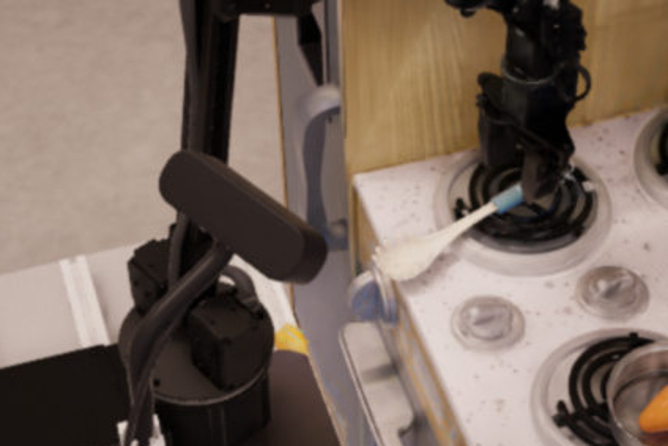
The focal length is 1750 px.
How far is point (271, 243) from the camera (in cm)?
79.9
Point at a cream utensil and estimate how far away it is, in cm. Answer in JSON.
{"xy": [397, 262], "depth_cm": 130.4}
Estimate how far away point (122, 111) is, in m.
2.337
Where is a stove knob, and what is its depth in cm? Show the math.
Pixel: (610, 293)
Opposite edges: (584, 289), (636, 289)
Apparent size = 636 - 584 = 52 px
Physical size ~ 3.7 cm
Distance from the camera = focal length * physical size / apparent size = 1750 * 3.7 / 52 = 124.5 cm
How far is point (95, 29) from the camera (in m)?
2.453
